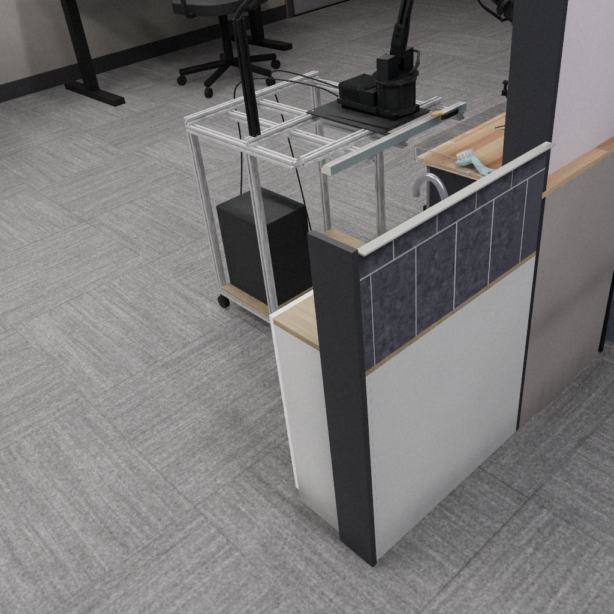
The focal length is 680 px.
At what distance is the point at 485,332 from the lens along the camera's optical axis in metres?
1.264

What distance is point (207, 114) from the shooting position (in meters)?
1.762

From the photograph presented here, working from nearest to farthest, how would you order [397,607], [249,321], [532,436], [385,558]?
1. [397,607]
2. [385,558]
3. [532,436]
4. [249,321]

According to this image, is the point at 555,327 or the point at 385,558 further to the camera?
the point at 555,327

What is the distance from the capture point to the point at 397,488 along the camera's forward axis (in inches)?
49.51

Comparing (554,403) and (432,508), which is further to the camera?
(554,403)

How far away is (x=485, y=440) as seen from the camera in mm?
1451

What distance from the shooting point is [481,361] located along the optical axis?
1.297 metres

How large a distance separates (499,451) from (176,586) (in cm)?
74.5

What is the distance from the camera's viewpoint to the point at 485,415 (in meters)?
1.405

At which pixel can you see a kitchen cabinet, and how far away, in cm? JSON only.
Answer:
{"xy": [306, 295], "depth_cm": 122.5}

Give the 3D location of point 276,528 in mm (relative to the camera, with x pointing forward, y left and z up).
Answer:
(1395, 63, -457)

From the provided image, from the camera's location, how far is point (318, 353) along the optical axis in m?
1.113

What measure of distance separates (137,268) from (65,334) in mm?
388

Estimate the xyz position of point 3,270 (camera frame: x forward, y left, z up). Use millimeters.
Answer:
(2412, 1084, 130)

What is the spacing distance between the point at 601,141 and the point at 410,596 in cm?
96.3

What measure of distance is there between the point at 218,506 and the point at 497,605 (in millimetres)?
595

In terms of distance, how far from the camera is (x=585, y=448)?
149.2 centimetres
